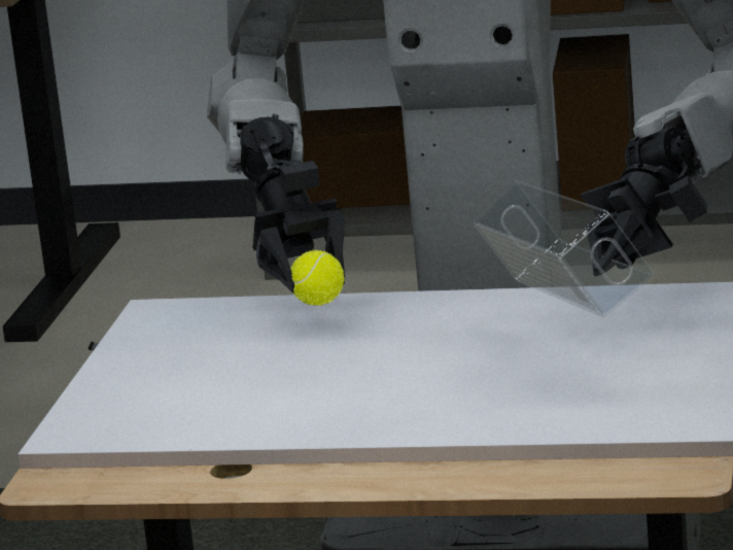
Operator: Tell me the distance between the camera and the clear plastic bin at [522, 217]. A rough figure will do. Write numbers in words.
Robot: two hundred ninety-five centimetres
Operator: distance camera the surface at [289, 155]
A rough figure will do. Write numbers in words.
Robot: three hundred twenty-four centimetres
Operator: distance from the surface at [423, 40] to the clear plastic bin at [522, 217]? A rough figure will do. Write numbers in words.
Robot: fifty centimetres
Operator: closer to camera: the surface at [678, 459] or the surface at [253, 307]?
Robot: the surface at [678, 459]
